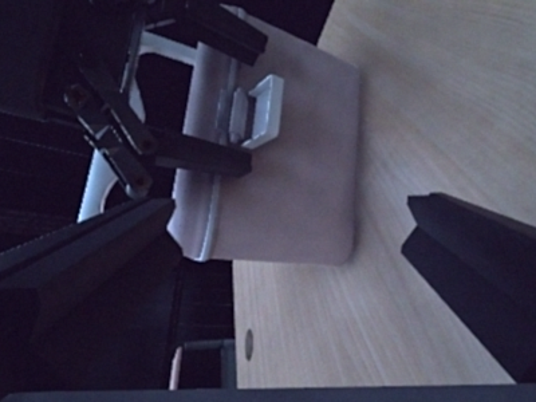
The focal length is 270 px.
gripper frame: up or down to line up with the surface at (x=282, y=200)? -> down
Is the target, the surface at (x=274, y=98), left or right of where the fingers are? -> left
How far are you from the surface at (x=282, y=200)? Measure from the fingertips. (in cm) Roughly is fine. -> 11 cm
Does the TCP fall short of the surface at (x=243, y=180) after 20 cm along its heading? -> no
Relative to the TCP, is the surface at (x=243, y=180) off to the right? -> no
